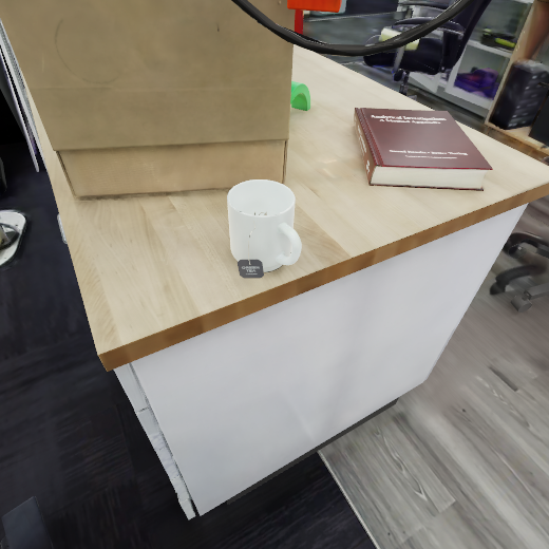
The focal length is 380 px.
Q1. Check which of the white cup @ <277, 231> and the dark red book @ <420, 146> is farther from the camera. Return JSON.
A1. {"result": "dark red book"}

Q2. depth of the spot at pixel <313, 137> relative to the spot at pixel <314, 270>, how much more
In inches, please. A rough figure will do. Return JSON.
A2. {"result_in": 11}

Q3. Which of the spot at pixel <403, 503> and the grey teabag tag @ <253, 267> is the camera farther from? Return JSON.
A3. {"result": "spot at pixel <403, 503>"}

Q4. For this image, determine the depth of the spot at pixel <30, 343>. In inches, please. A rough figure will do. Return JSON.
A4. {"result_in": 57}

